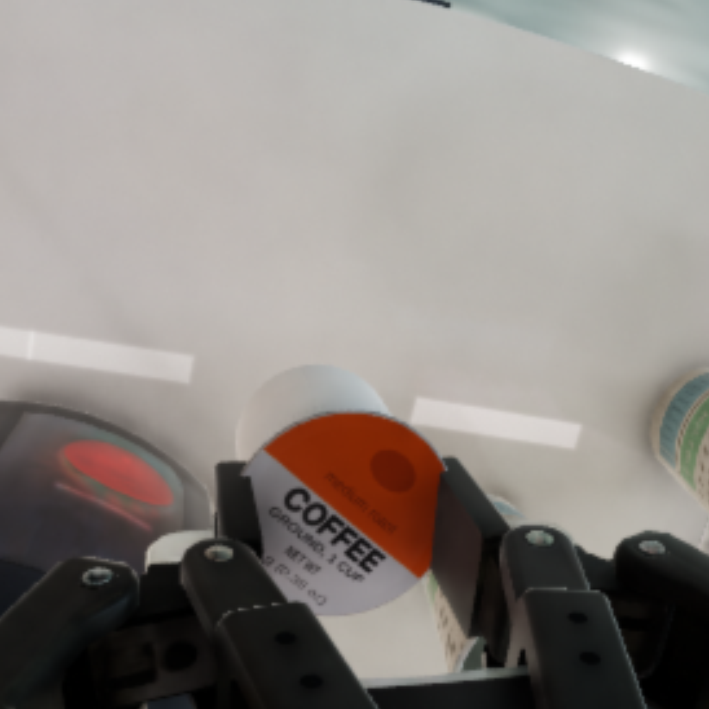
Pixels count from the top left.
> Need to know how much deeper point [699, 226] is than the coffee pod at [332, 549]. Report lengths in mm.
about 246 millimeters
> closest to cam between point [415, 373] and point [381, 578]?
point [381, 578]
> Depth reading at point [187, 208] in mm?
about 356 millimeters
> Based on this photo, what's the distance between the coffee pod at [332, 549] and point [332, 172] in mm?
about 235 millimeters
> closer one? point [464, 379] / point [71, 120]
point [71, 120]
> Say how far point [464, 379] is from point [699, 226]. Report lengths in mm.
about 150 millimeters
> i need the depth for point [332, 172]
Report lengths in mm.
about 365 millimeters
